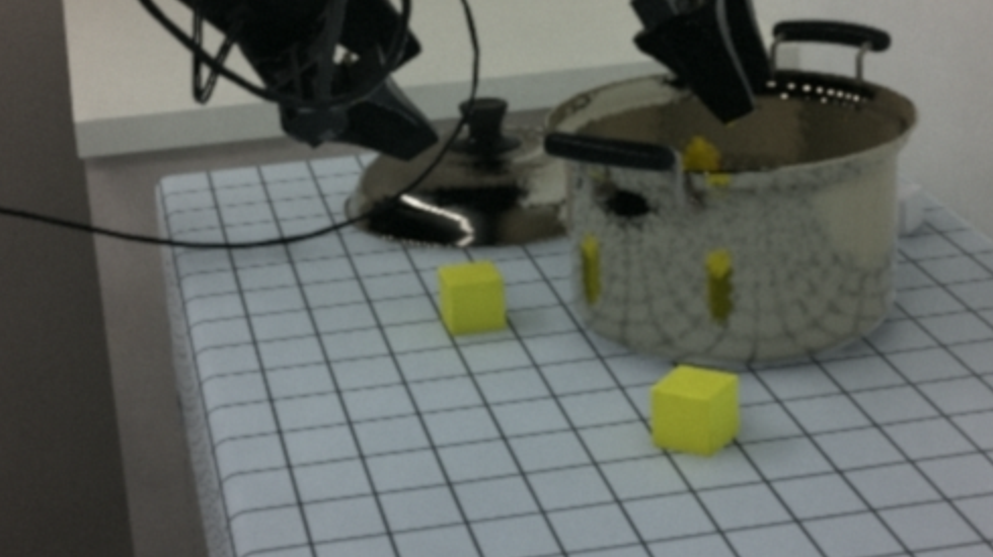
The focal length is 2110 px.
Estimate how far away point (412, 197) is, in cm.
144.8
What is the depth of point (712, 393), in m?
1.094
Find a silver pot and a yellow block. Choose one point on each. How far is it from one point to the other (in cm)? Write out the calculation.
Silver pot: pixel (688, 185), depth ≈ 116.1 cm
Yellow block: pixel (467, 314), depth ≈ 127.8 cm
Gap in the image plane ≈ 14.1 cm
Depth gap = 127.8 - 116.1 = 11.7 cm
Distance = √(gap in the image plane² + depth gap²) = √(14.1² + 11.7²) = 18.3 cm
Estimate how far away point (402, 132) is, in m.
0.958
